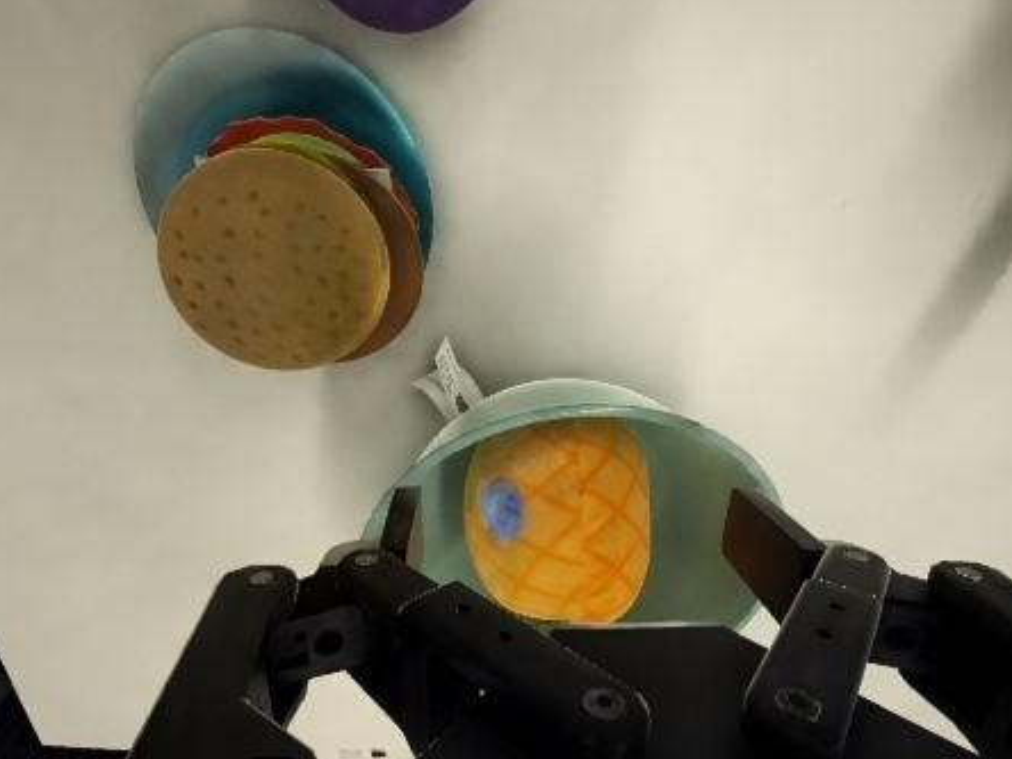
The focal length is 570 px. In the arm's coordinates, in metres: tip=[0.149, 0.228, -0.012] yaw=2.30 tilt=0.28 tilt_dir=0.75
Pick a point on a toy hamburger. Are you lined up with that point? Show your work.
Toy hamburger: pixel (279, 283)
Spot straight below the gripper: (541, 386)
Gap right in the picture ≈ -0.084 m
Gap up in the picture ≈ 0.053 m
Picture right, in the arm's axes = (cos(yaw), sin(yaw)) = (cos(2.30), sin(2.30)) = (-0.666, 0.746)
Picture up, in the arm's axes = (-sin(yaw), cos(yaw)) = (-0.746, -0.666)
Move = gap right × picture right + gap up × picture up = -0.084 × (-0.666, 0.746) + 0.053 × (-0.746, -0.666) = (0.016, -0.098) m
New position = tip + move = (0.149, 0.228) + (0.016, -0.098) = (0.165, 0.130) m
Distance to move = √(0.016² + (-0.098)²) = 0.099 m
Lined up (within 0.02 m)? 0.099 ≥ 0.02, so no
